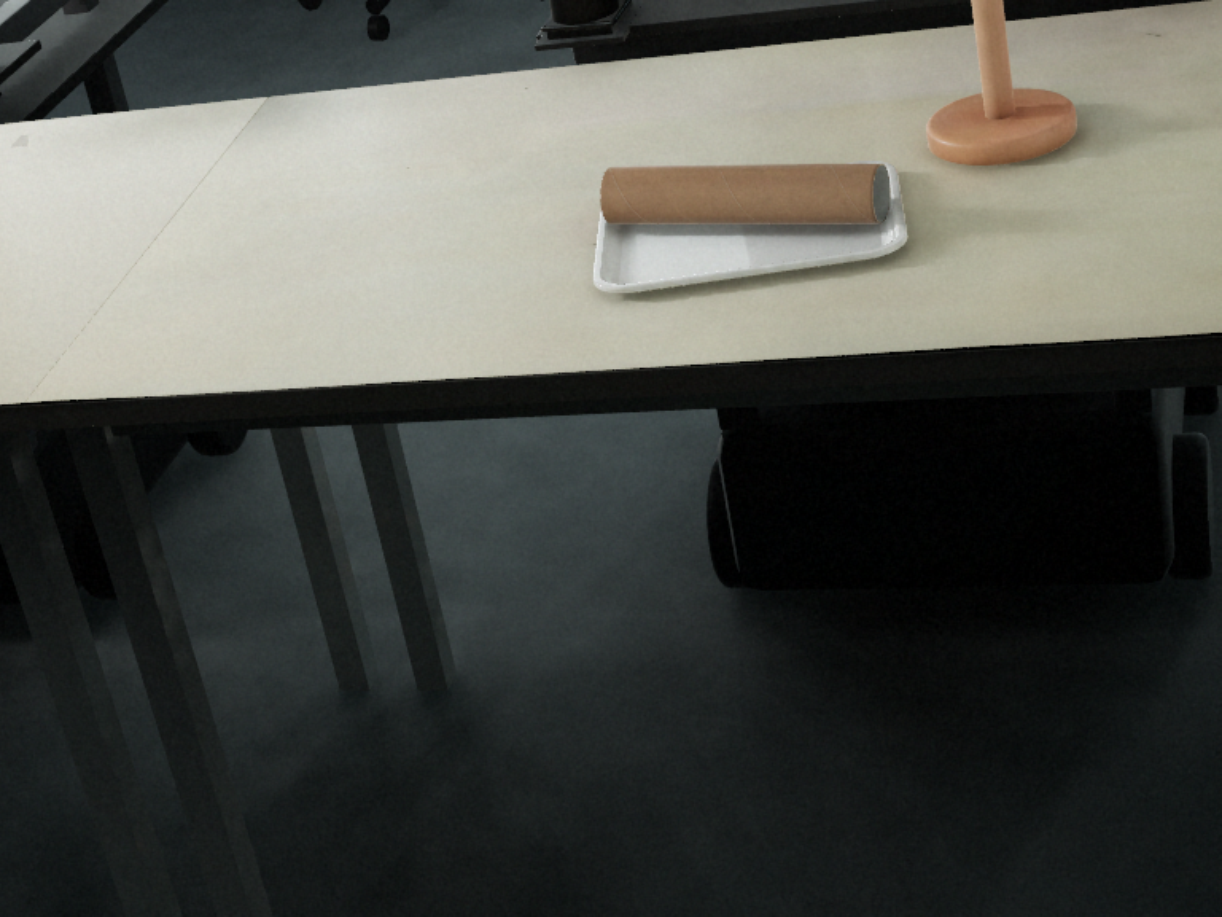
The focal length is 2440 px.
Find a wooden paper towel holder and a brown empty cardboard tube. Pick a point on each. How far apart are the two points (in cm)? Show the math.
Wooden paper towel holder: pixel (1041, 117), depth ≈ 213.1 cm
Brown empty cardboard tube: pixel (673, 201), depth ≈ 210.0 cm
Offset across the image ≈ 33.4 cm
Depth offset = 213.1 - 210.0 = 3.1 cm
Straight-line distance = sqrt(offset across the image^2 + depth offset^2) = sqrt(33.4^2 + 3.1^2) = 33.5 cm
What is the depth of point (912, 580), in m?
2.816
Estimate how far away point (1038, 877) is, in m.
2.430
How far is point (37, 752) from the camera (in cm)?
302.7
